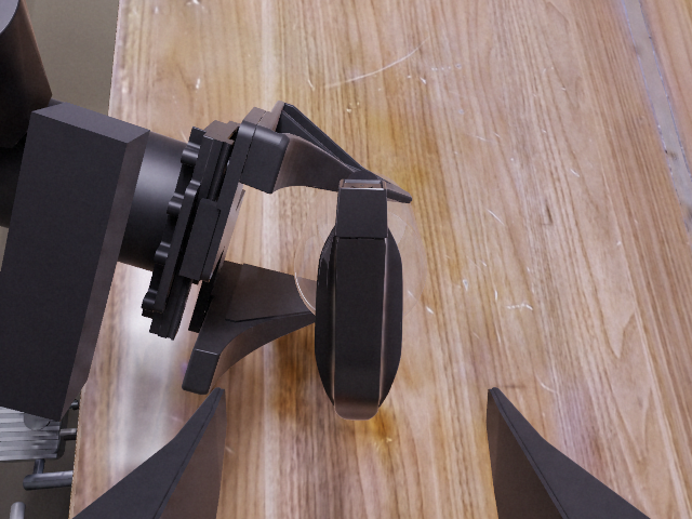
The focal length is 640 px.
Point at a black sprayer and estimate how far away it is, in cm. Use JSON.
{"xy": [367, 260], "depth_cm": 19.4}
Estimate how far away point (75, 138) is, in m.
0.169
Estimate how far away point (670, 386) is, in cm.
47.1
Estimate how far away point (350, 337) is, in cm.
20.2
